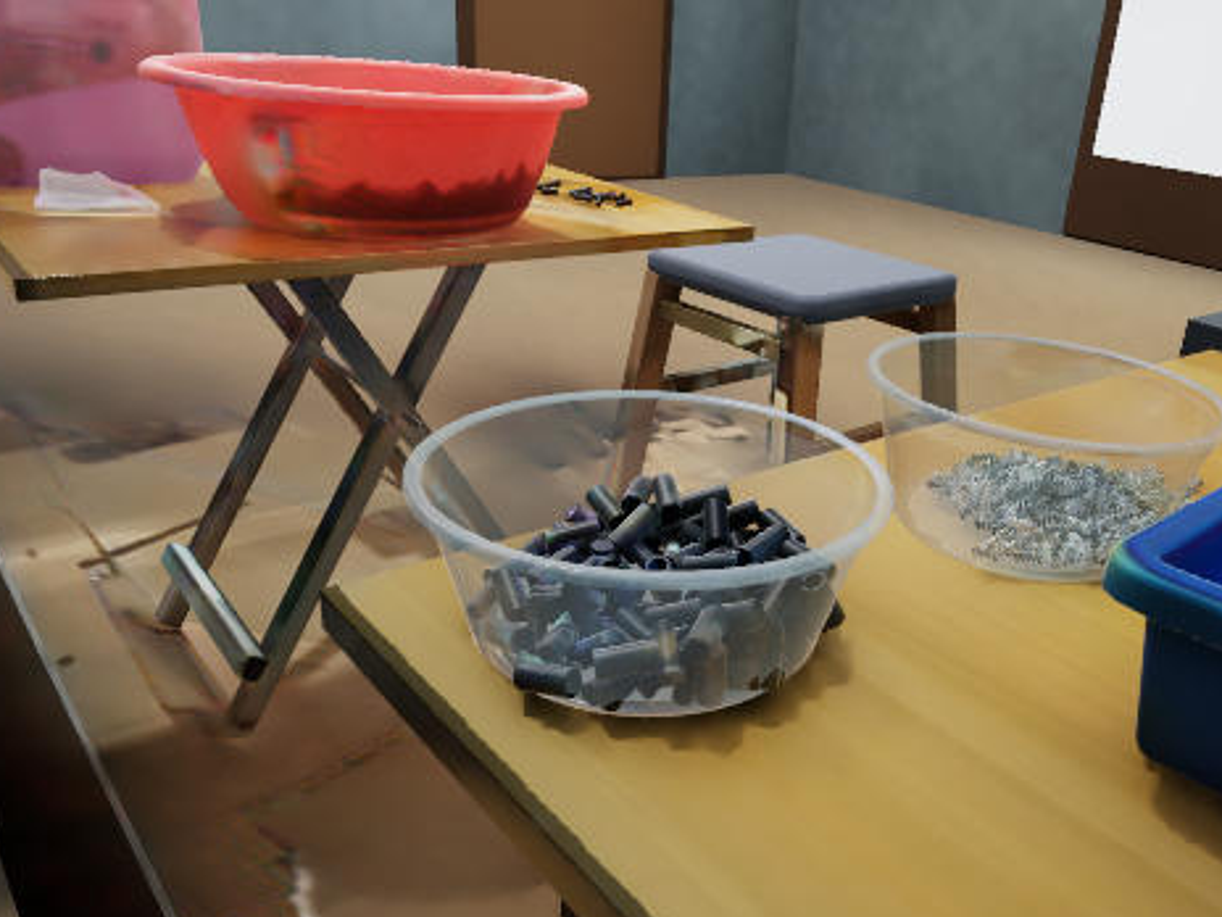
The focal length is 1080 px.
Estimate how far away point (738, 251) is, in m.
1.508
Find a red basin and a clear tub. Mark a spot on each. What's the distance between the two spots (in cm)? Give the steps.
Red basin: at (362, 162), depth ≈ 77.6 cm
Clear tub: at (772, 610), depth ≈ 28.5 cm
Offset in the image plane ≈ 39.1 cm
Depth offset = 77.6 - 28.5 = 49.1 cm
Total distance = sqrt(offset in the image plane^2 + depth offset^2) = sqrt(39.1^2 + 49.1^2) = 62.8 cm
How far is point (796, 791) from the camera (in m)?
0.276
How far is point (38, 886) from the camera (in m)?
0.859
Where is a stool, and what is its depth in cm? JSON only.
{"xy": [841, 275], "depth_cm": 141.7}
